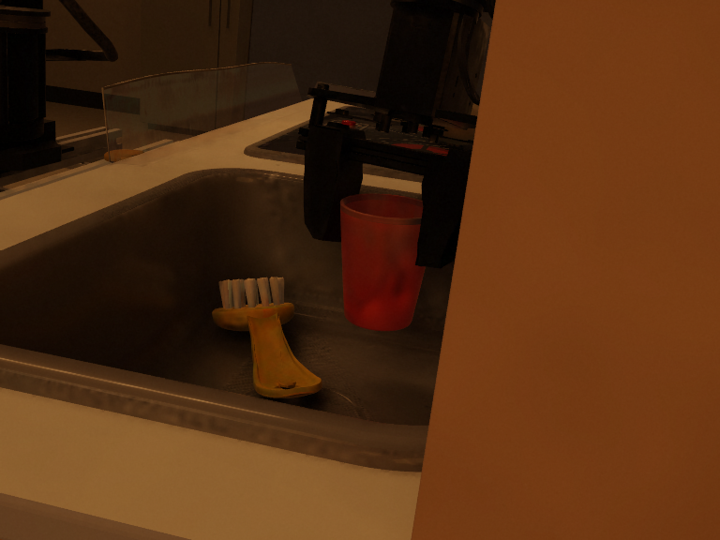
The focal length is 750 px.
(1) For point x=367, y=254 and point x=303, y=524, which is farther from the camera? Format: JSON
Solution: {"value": "point x=367, y=254"}
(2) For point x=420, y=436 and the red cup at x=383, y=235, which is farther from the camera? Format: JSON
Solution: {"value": "red cup at x=383, y=235"}
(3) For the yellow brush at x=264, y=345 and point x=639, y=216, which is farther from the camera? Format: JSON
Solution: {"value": "yellow brush at x=264, y=345"}
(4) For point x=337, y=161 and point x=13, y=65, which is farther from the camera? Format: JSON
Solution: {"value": "point x=13, y=65"}
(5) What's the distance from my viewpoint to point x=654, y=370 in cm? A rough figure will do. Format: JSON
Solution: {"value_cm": 12}
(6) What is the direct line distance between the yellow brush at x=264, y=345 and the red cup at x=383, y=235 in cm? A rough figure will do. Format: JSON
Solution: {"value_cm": 8}
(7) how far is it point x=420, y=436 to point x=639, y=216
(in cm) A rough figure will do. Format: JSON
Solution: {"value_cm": 8}
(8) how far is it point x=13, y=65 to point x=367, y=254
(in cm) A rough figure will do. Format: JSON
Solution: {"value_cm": 31}
